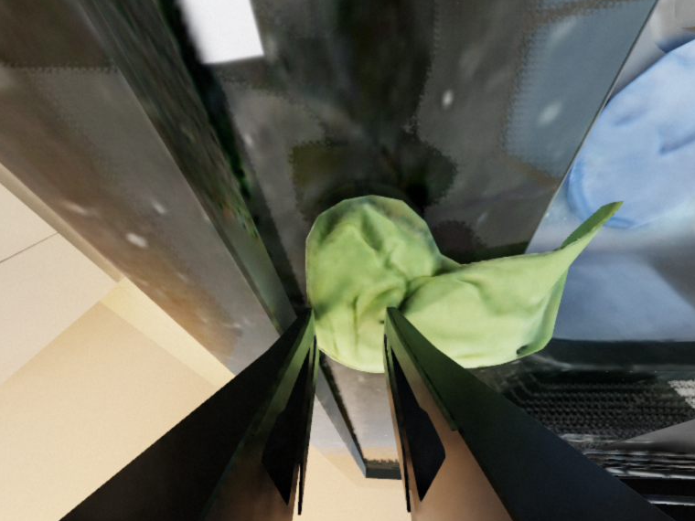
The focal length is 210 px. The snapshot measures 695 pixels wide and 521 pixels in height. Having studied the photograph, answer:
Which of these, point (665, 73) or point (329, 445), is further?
point (329, 445)

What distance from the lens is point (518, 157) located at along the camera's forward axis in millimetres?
61

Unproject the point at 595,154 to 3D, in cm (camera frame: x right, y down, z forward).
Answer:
(20.6, -8.8, 17.7)

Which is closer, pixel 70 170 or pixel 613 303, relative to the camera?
pixel 70 170

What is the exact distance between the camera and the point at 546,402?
0.185 metres

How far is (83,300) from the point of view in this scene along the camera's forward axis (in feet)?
4.000

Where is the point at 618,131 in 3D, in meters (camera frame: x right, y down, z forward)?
(0.206, -0.099, 0.162)

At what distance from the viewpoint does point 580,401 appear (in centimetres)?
18.1

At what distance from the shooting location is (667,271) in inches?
7.62

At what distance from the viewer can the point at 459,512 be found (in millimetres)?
40

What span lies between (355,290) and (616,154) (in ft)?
0.822

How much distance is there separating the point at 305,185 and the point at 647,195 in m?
0.304

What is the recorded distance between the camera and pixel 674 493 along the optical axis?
0.712ft

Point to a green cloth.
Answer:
[384, 271]

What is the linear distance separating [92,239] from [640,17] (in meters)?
0.146

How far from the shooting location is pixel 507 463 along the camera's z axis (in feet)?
0.107

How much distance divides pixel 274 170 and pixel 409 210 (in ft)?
0.145

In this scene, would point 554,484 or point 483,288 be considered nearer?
point 554,484
